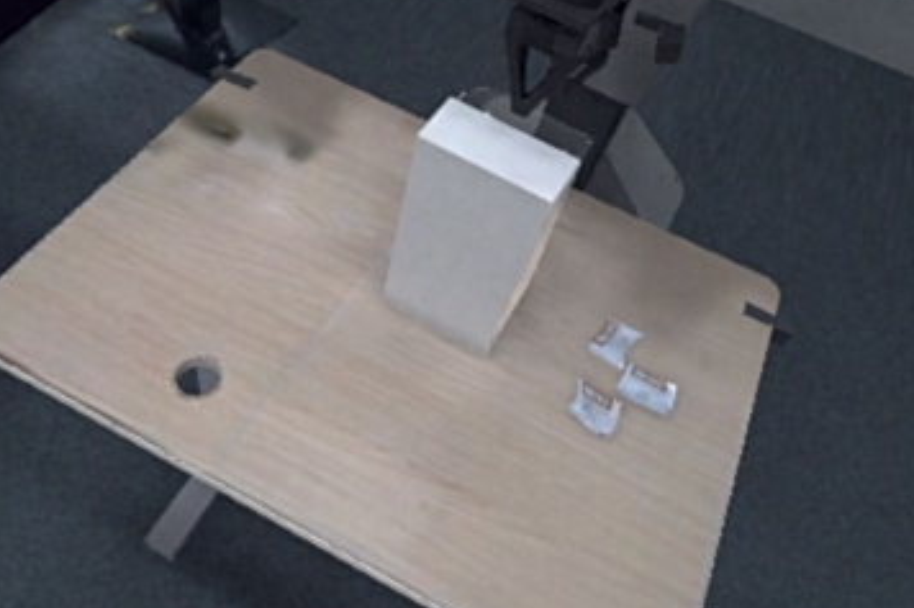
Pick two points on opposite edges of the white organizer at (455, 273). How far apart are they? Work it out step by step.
Actual size ≈ 15.3 cm
Edges: (405, 184), (544, 248)
Size in the image = √((544 − 405)² + (248 − 184)²) = 153 px
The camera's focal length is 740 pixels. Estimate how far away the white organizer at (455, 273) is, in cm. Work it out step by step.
Distance from the camera = focal length × actual size / size in the image = 740 × 15.3 / 153 = 74.0 cm
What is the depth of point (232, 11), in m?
2.260
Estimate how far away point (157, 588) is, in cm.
133.6
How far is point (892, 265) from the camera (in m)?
2.087
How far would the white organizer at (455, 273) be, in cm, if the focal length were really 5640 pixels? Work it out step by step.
Distance from the camera = focal length × actual size / size in the image = 5640 × 15.3 / 153 = 564.0 cm
